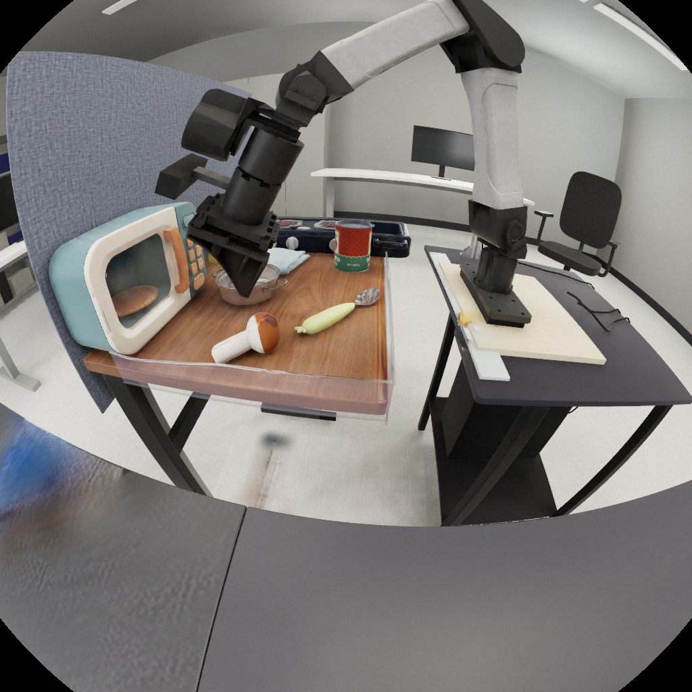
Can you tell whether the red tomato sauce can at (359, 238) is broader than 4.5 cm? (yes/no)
Yes.
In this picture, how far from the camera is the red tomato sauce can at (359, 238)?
49.3 cm.
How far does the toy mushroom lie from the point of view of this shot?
30.7 cm.
